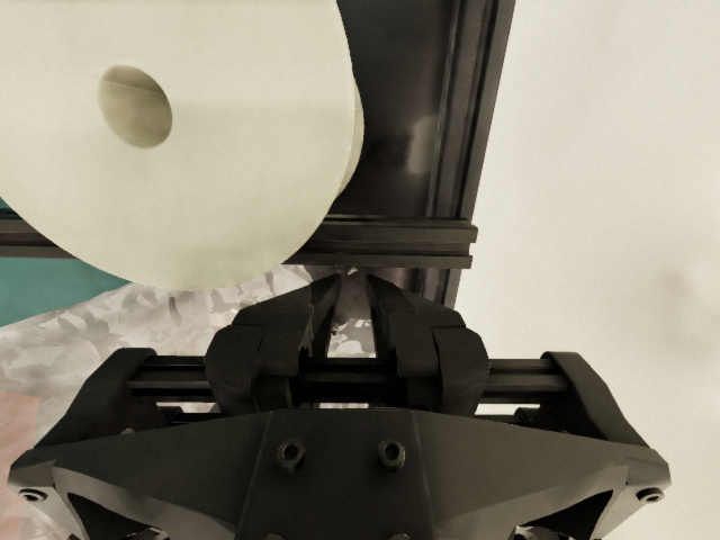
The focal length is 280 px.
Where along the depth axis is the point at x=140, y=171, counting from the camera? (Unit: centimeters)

around 7.3cm

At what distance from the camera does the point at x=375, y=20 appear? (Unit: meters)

around 0.126m

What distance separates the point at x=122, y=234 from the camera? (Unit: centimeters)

around 8.0cm

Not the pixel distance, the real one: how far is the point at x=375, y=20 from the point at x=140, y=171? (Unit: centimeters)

around 12.0cm

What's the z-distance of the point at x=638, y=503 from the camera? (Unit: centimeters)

around 6.8cm

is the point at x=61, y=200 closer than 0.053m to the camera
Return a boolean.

false

